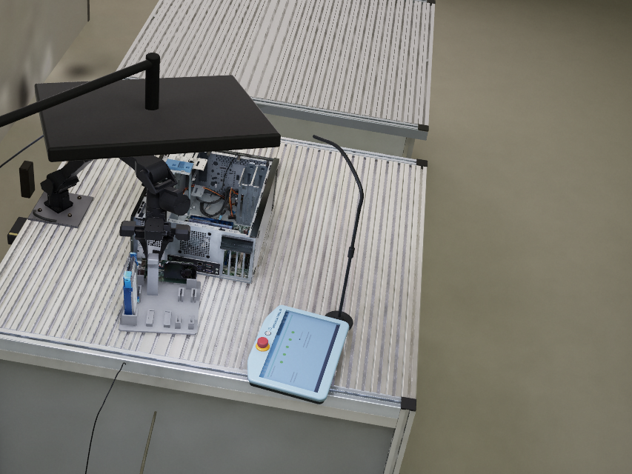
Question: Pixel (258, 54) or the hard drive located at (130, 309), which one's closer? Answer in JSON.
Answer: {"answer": "hard drive located at (130, 309)"}

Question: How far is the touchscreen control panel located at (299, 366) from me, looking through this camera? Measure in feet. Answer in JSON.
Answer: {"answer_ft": 8.2}

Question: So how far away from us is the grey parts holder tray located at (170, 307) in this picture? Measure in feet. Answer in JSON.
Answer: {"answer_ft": 8.7}

